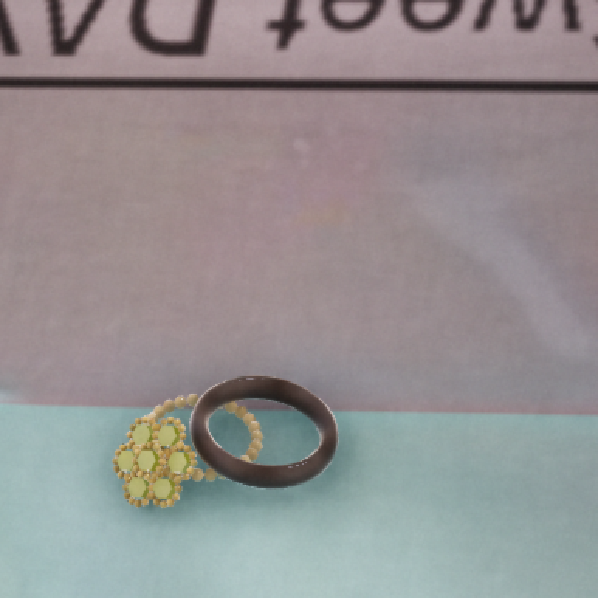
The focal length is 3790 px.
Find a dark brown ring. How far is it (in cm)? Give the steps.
Position in the image: (273, 388)
Endpoints: (190, 414), (336, 450)
Span in the image = sqrt((336 - 190)^2 + (450 - 414)^2) = 150 px
Actual span: about 2.3 cm
Depth = focal length * actual span / span in the image = 3790 * 2.3 / 150 = 58.1 cm
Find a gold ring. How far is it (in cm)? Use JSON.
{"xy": [140, 482], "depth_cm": 57.2}
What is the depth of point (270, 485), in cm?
56.7
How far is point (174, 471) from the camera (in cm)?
57.0
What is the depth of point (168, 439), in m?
0.57
